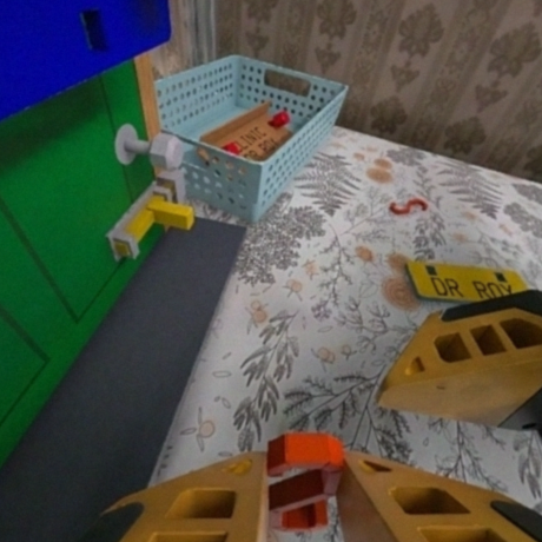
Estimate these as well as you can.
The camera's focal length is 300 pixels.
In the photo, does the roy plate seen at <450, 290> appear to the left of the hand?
No.
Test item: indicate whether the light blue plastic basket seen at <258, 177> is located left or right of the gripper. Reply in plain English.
That's left.
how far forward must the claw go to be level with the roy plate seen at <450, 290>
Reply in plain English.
Something like 0.215 meters.
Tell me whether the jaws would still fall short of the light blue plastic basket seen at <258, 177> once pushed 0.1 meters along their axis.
Yes.
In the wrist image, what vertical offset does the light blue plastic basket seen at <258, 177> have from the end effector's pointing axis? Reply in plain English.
0.105 meters up relative to the gripper axis.
